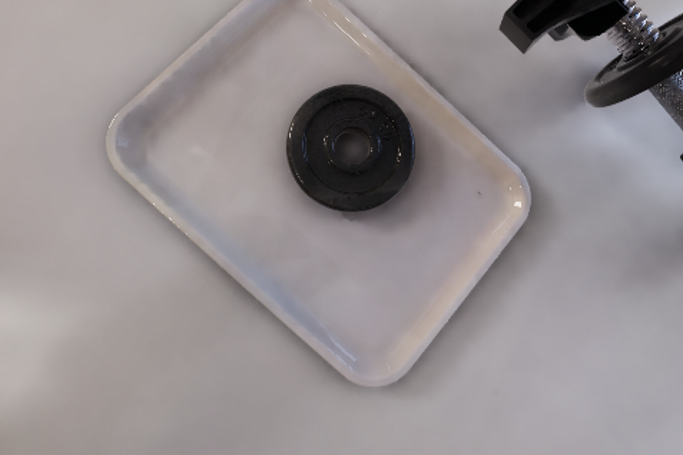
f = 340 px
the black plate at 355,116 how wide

91 mm.

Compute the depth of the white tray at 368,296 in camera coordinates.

244 mm.

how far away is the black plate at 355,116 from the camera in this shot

245 mm.

